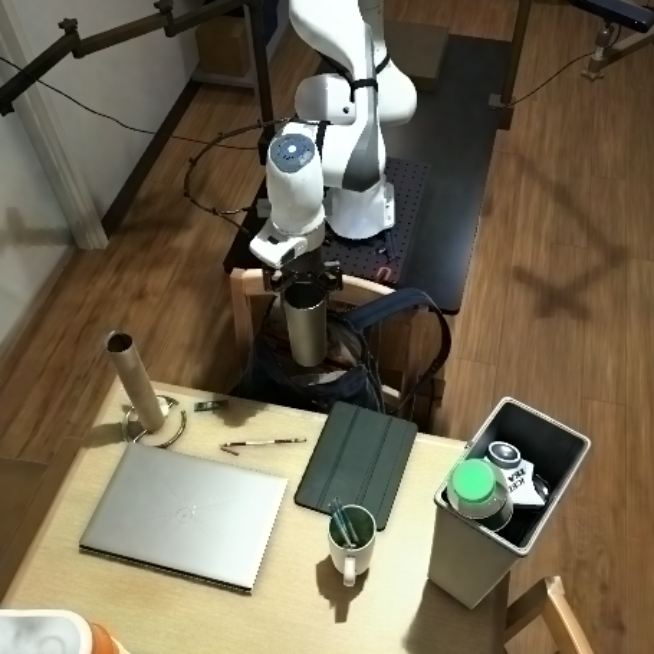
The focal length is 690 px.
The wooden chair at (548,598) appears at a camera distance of one hundred twelve centimetres.
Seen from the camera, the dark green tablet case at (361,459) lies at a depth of one hundred thirty-nine centimetres.
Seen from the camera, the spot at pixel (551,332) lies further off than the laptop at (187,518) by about one hundred twenty-five centimetres.
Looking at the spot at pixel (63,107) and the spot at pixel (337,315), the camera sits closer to the spot at pixel (337,315).
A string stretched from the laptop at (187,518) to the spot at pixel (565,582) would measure one hundred twenty-five centimetres.
